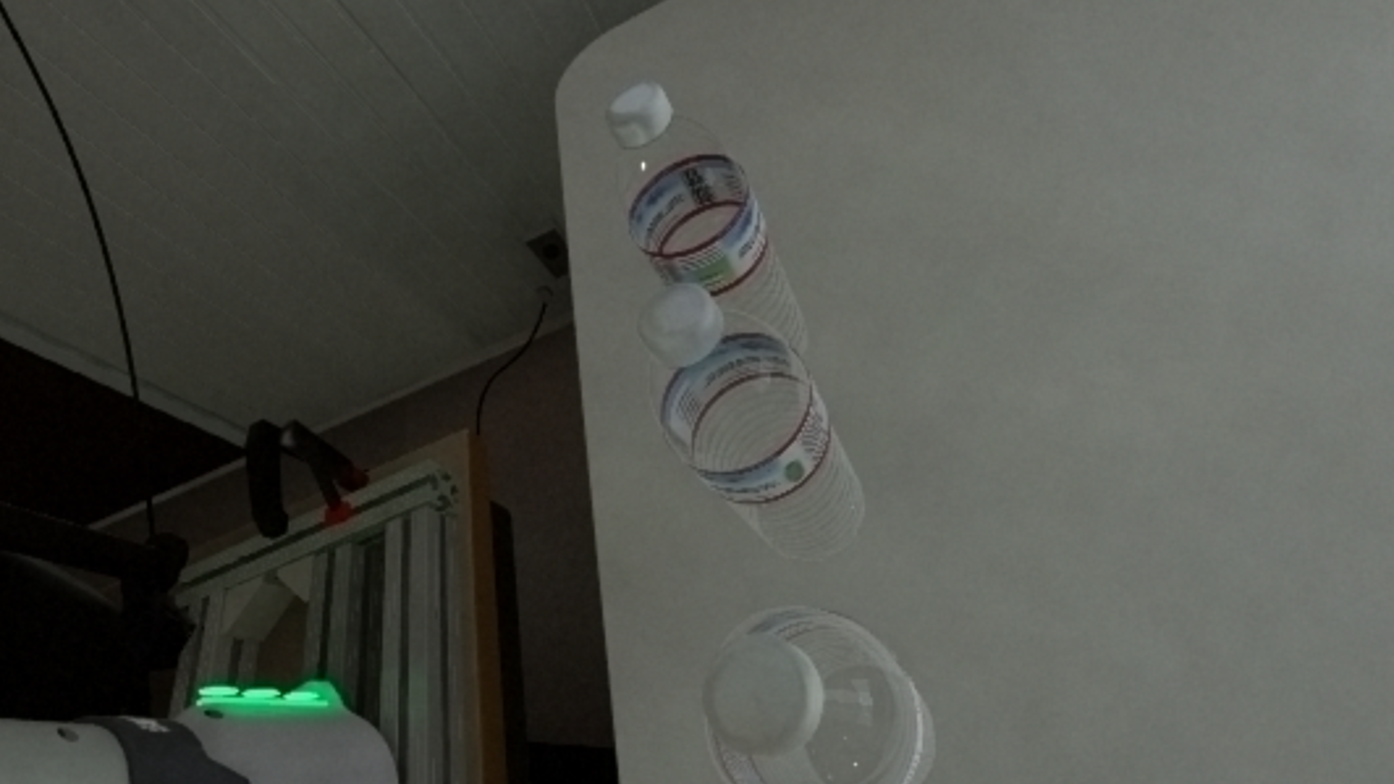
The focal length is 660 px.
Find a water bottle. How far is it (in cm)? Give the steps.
Location: (792, 483)
Endpoints: (694, 473), (824, 407)
Span in the image = √((824 − 694)² + (473 − 407)²) = 146 px
Physical span ≈ 6.1 cm
Depth = focal length × physical span ÷ span in the image = 660 × 6.1 ÷ 146 = 27.6 cm
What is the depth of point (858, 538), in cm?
36.4
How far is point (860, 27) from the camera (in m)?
0.552
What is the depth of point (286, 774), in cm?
35.2
